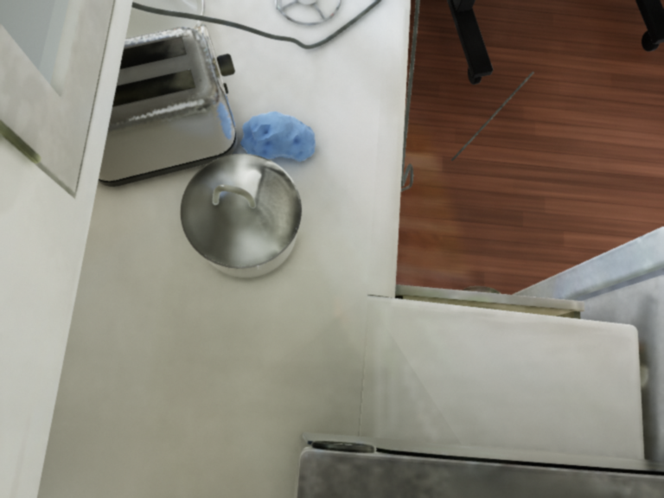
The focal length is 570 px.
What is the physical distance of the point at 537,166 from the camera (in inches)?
78.60

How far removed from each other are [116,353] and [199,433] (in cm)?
17.9

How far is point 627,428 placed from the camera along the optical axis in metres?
0.90

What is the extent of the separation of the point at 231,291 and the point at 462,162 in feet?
4.23

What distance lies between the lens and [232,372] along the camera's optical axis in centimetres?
88.5

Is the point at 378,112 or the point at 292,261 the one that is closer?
the point at 292,261

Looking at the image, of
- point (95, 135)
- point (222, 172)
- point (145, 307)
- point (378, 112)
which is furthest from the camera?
point (378, 112)

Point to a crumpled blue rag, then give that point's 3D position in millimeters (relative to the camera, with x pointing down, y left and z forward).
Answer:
[284,139], at (-176, 76, 916)

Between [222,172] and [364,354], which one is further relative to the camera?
[364,354]

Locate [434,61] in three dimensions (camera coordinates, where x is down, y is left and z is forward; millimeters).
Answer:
(-681, -373, 2073)

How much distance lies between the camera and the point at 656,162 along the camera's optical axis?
2027 millimetres

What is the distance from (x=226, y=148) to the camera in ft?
3.08

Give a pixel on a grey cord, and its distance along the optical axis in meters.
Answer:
[271, 36], 0.950 meters

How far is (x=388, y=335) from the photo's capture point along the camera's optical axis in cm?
91.3

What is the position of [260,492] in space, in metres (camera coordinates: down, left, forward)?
(0.361, 0.106, 0.846)

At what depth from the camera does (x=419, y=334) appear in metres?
0.92

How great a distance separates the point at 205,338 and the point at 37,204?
1.825ft

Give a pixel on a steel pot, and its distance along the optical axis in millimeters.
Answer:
(237, 272), 875 millimeters

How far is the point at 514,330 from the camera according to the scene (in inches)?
36.53

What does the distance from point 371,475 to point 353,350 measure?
0.34 meters
